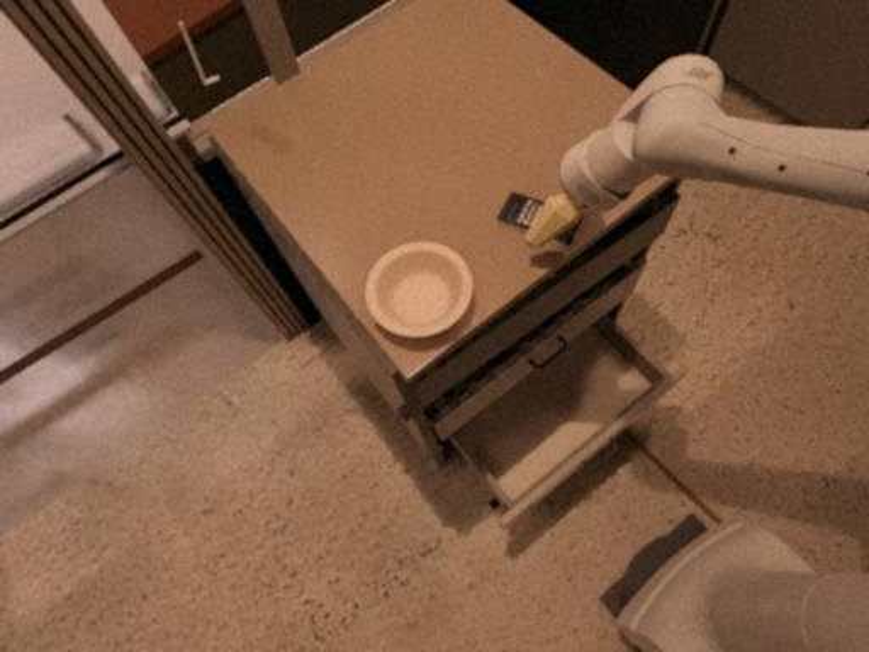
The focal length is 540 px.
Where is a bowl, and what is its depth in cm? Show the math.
Pixel: (435, 272)
Endpoints: (365, 289), (471, 289)
Size in pixels = 471 − 365 = 106 px
True size ≈ 15.8 cm
Distance from the camera = focal length × true size / size in pixels = 540 × 15.8 / 106 = 80.5 cm
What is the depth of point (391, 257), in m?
0.83
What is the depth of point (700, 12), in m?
1.95
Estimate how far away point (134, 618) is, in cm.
151.3
